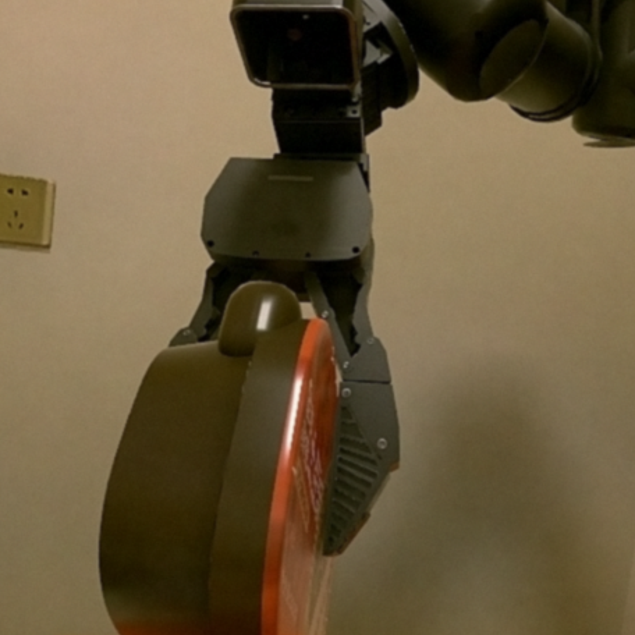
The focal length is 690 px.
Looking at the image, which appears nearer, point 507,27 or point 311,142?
point 311,142

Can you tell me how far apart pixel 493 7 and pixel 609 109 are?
24.6cm

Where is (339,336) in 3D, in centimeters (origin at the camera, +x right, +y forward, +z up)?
(1.0, 31.9, -0.8)

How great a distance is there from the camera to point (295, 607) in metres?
0.23

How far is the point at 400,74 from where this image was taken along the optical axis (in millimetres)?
383

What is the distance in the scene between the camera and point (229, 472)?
0.19 meters

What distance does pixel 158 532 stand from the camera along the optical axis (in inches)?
7.65

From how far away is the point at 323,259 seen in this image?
1.042ft

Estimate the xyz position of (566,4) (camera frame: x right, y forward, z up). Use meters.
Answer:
(0.202, 0.545, 0.255)

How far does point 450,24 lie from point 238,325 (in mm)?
242

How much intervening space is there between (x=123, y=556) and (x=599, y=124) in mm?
524

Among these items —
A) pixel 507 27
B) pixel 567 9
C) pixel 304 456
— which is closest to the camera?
pixel 304 456

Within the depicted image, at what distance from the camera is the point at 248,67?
0.29m

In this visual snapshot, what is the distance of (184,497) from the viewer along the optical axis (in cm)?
19.5

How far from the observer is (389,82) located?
1.286 ft

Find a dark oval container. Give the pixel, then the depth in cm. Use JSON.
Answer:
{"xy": [240, 444], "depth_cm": 19.3}

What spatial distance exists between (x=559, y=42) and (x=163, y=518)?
1.392 ft
